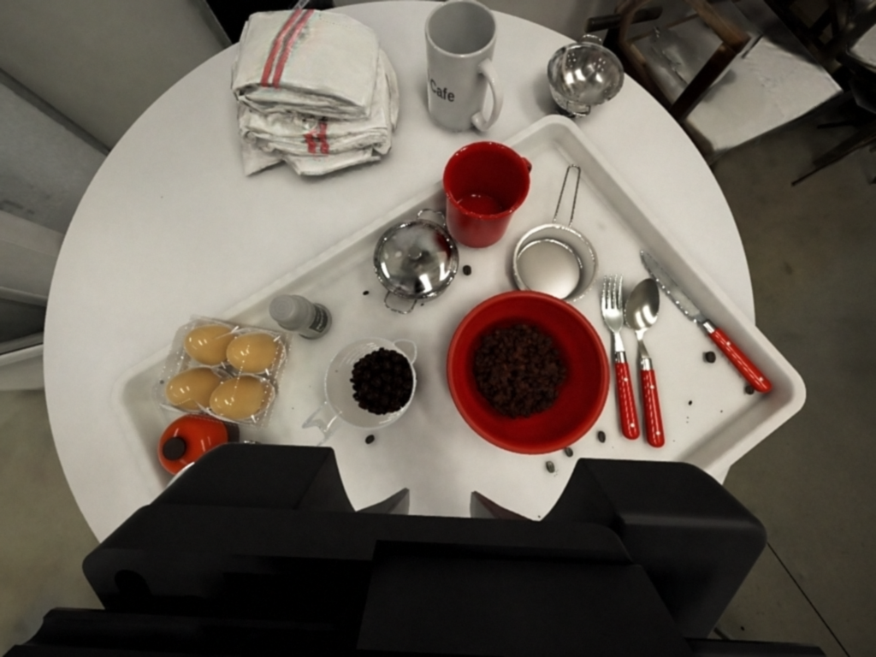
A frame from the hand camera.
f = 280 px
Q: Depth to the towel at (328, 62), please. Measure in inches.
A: 12.7 in
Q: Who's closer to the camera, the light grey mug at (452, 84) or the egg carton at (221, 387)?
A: the egg carton
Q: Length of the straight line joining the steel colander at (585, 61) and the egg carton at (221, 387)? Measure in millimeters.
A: 607 mm
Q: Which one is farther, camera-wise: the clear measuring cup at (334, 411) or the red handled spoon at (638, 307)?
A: the red handled spoon
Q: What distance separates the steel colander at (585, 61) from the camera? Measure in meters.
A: 0.389 m
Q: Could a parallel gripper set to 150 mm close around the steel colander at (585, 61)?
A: yes
